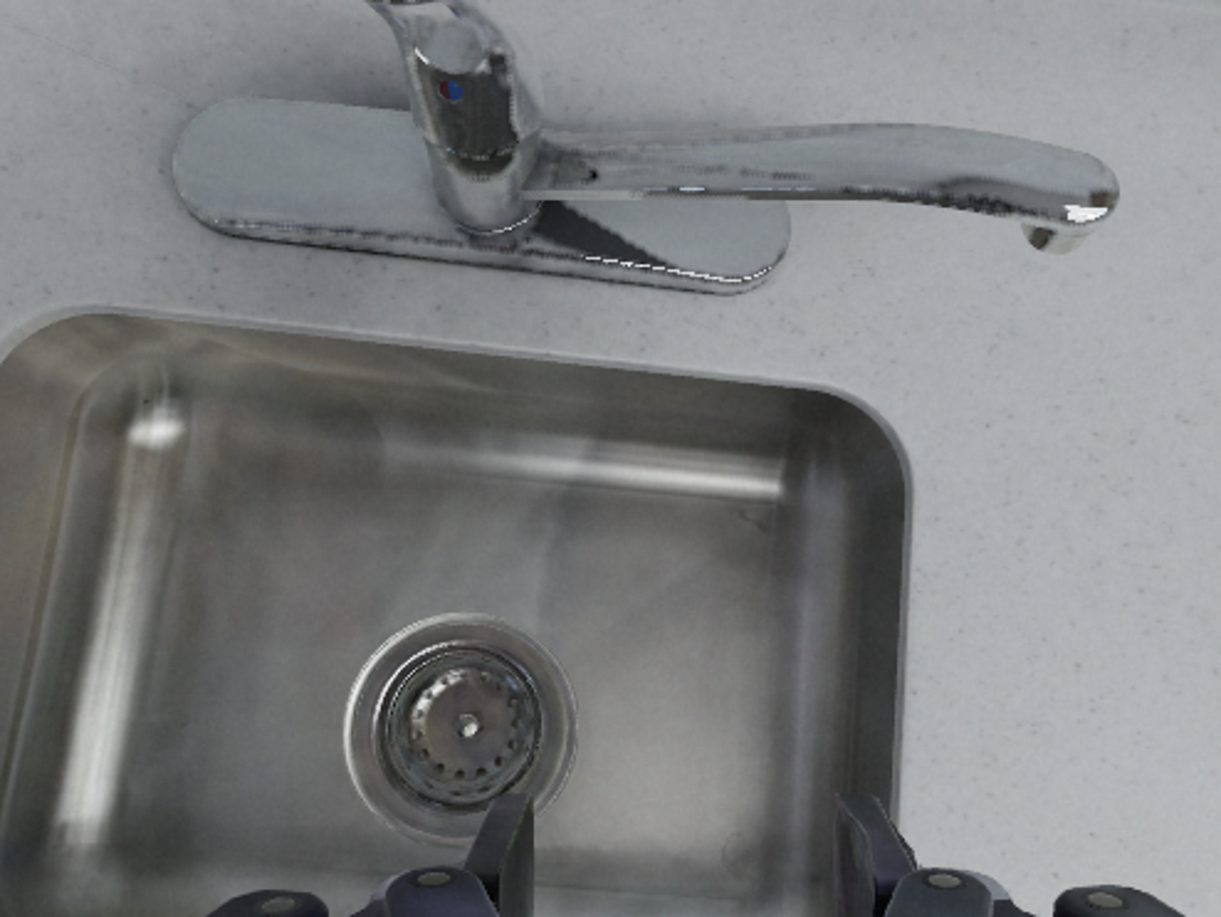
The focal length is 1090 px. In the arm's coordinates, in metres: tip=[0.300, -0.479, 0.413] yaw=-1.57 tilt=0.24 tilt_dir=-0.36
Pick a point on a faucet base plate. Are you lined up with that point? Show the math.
Faucet base plate: at (243, 166)
Spot straight below the gripper: (608, 738)
Gap right in the picture ≈ -0.154 m
Gap up in the picture ≈ 0.234 m
Picture right, in the arm's axes = (cos(yaw), sin(yaw)) = (cos(-1.57), sin(-1.57)) = (0.001, -1.000)
Picture up, in the arm's axes = (-sin(yaw), cos(yaw)) = (1.000, 0.001)
Move = gap right × picture right + gap up × picture up = -0.154 × (0.001, -1.000) + 0.234 × (1.000, 0.001) = (0.234, 0.154) m
Target = tip + move = (0.300, -0.479) + (0.234, 0.154) = (0.534, -0.325) m
Length of the move = √(0.234² + 0.154²) = 0.280 m
Lined up (within 0.02 m)? 0.280 ≥ 0.02, so no
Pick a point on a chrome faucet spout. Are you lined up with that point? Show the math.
Chrome faucet spout: at (663, 161)
Spot straight below the gripper: (608, 738)
Gap right in the picture ≈ 0.010 m
Gap up in the picture ≈ 0.206 m
Picture right, in the arm's axes = (cos(yaw), sin(yaw)) = (cos(-1.57), sin(-1.57)) = (0.001, -1.000)
Picture up, in the arm's axes = (-sin(yaw), cos(yaw)) = (1.000, 0.001)
Move = gap right × picture right + gap up × picture up = 0.010 × (0.001, -1.000) + 0.206 × (1.000, 0.001) = (0.206, -0.010) m
Target = tip + move = (0.300, -0.479) + (0.206, -0.010) = (0.506, -0.489) m
Length of the move = √(0.206² + (-0.010)²) = 0.206 m
Lined up (within 0.02 m)? 0.206 ≥ 0.02, so no
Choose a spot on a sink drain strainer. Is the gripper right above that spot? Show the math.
Sink drain strainer: at (458, 718)
Spot straight below the gripper: (608, 738)
Gap right in the picture ≈ -0.081 m
Gap up in the picture ≈ 0.010 m
Picture right, in the arm's axes = (cos(yaw), sin(yaw)) = (cos(-1.57), sin(-1.57)) = (0.001, -1.000)
Picture up, in the arm's axes = (-sin(yaw), cos(yaw)) = (1.000, 0.001)
Move = gap right × picture right + gap up × picture up = -0.081 × (0.001, -1.000) + 0.010 × (1.000, 0.001) = (0.010, 0.081) m
Target = tip + move = (0.300, -0.479) + (0.010, 0.081) = (0.310, -0.398) m
Length of the move = √(0.010² + 0.081²) = 0.082 m
Lined up (within 0.02 m)? 0.082 ≥ 0.02, so no
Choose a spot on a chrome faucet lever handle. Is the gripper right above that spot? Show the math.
Chrome faucet lever handle: at (468, 70)
Spot straight below the gripper: (608, 738)
Gap right in the picture ≈ -0.054 m
Gap up in the picture ≈ 0.220 m
Picture right, in the arm's axes = (cos(yaw), sin(yaw)) = (cos(-1.57), sin(-1.57)) = (0.001, -1.000)
Picture up, in the arm's axes = (-sin(yaw), cos(yaw)) = (1.000, 0.001)
Move = gap right × picture right + gap up × picture up = -0.054 × (0.001, -1.000) + 0.220 × (1.000, 0.001) = (0.220, 0.054) m
Target = tip + move = (0.300, -0.479) + (0.220, 0.054) = (0.520, -0.425) m
Length of the move = √(0.220² + 0.054²) = 0.227 m
Lined up (within 0.02 m)? 0.227 ≥ 0.02, so no
